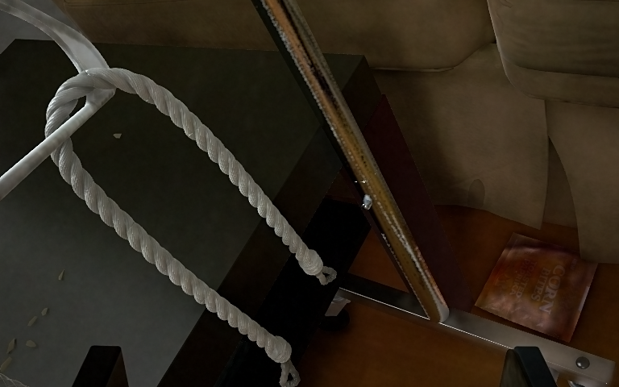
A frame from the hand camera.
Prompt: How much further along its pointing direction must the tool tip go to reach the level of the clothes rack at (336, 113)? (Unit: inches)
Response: About 12.0 inches, forward only.

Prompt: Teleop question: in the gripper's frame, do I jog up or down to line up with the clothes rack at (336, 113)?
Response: Go down.

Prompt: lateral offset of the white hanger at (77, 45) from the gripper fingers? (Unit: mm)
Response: Roughly 137 millimetres to the left.

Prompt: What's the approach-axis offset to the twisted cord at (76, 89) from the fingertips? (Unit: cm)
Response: 20.0 centimetres.

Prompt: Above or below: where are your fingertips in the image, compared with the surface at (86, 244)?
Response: The fingertips appear below the surface at (86, 244) in the image.

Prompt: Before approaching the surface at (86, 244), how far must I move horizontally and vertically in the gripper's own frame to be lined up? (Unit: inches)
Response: It's 7.2 inches to the left and 6.9 inches down in the gripper's frame.

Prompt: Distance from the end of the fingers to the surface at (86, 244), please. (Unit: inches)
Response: About 15.6 inches straight-line.

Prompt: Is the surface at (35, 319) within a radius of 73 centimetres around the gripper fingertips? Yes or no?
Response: yes

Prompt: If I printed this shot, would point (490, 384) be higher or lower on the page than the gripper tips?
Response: Point (490, 384) is lower in the shot.

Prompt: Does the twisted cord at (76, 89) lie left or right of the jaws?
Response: Hmm, left.

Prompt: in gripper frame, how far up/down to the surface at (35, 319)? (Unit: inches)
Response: The gripper's vertical error to the surface at (35, 319), expressed in its own frame, is 8.2 inches down.

